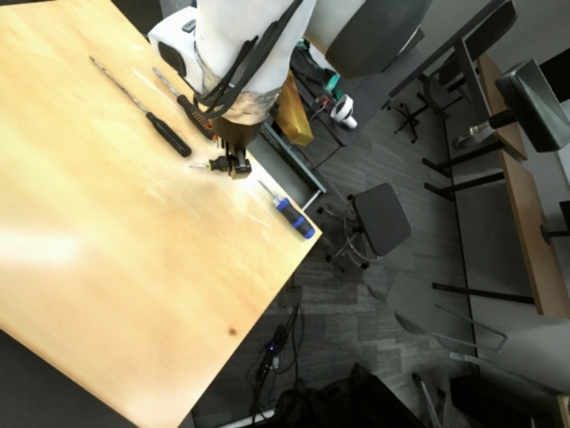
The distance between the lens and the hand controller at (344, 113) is 61 cm.
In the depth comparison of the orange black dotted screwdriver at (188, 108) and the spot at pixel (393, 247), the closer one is the orange black dotted screwdriver at (188, 108).
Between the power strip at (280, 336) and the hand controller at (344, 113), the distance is 132 cm.
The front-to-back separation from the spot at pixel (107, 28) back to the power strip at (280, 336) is 79 cm.
